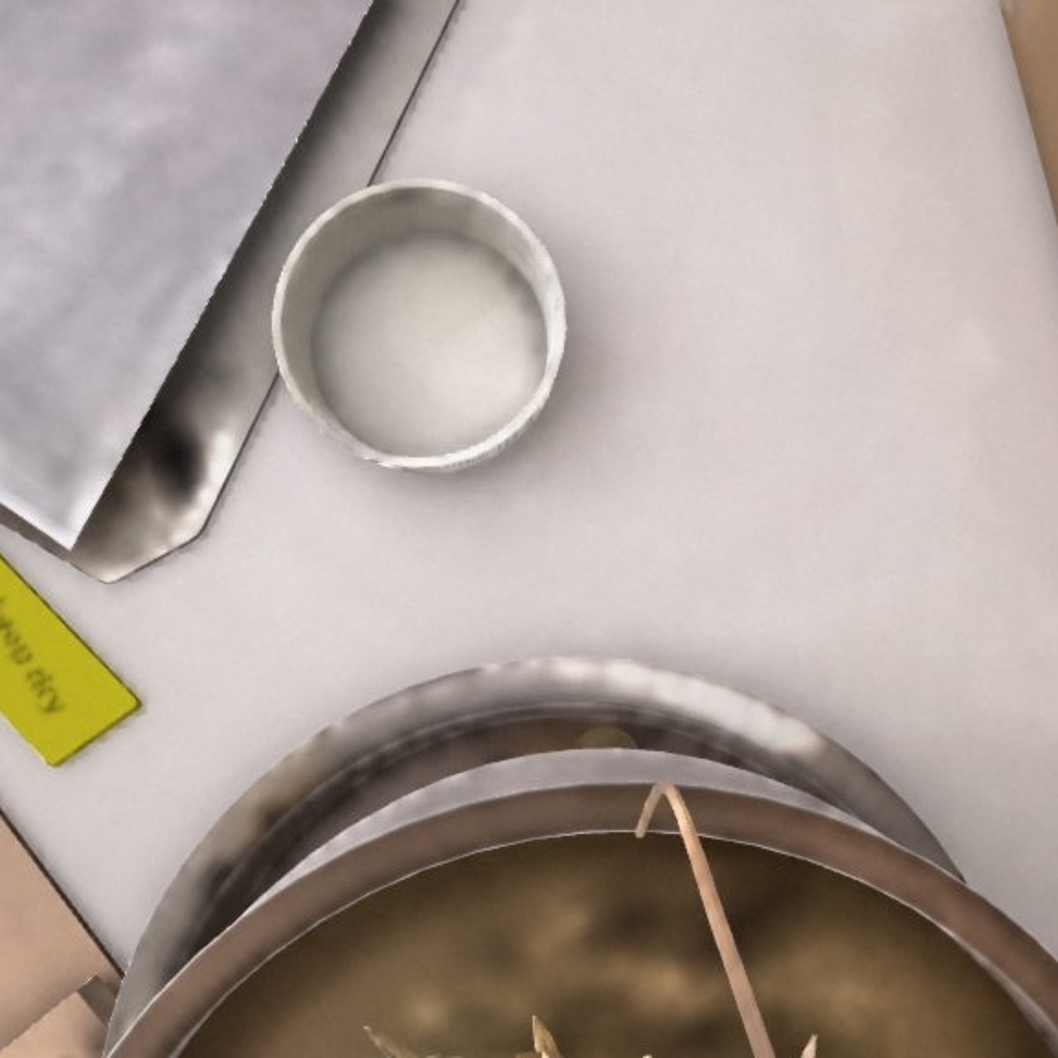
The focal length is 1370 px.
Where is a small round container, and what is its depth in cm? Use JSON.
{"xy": [438, 272], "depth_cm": 44.7}
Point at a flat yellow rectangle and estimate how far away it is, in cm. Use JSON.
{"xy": [19, 645], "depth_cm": 43.4}
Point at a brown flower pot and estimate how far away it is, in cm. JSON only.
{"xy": [643, 961], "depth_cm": 25.7}
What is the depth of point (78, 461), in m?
0.419
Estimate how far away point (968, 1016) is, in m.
0.265
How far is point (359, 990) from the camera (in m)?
0.258
